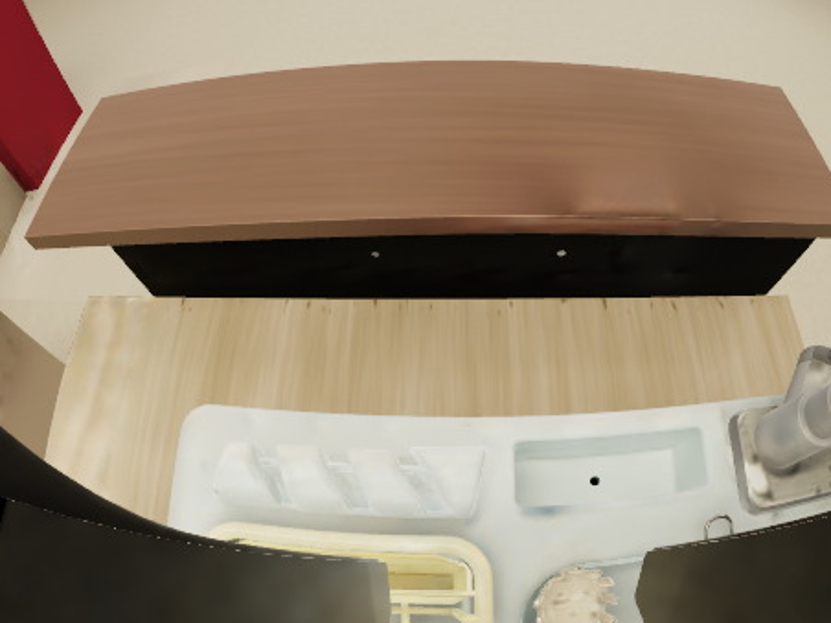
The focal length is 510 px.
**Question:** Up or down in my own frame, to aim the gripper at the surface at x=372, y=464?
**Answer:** down

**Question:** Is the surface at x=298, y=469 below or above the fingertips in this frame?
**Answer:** above

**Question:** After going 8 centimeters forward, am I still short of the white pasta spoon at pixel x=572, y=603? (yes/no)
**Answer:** yes

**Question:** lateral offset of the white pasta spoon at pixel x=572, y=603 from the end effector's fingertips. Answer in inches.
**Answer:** 1.8 right

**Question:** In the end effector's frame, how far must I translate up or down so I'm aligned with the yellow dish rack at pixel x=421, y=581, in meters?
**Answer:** 0.122 down

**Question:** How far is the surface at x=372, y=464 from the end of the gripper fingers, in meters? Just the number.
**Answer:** 0.138

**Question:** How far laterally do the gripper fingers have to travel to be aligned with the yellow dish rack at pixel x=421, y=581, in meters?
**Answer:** 0.027 left

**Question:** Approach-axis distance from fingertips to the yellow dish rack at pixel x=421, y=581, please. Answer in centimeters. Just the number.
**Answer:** 12.6

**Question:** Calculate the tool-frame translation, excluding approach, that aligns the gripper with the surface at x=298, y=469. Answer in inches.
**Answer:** 3.0 left; 2.1 down

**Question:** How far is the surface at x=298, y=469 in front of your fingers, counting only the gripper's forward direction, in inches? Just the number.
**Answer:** 4.6

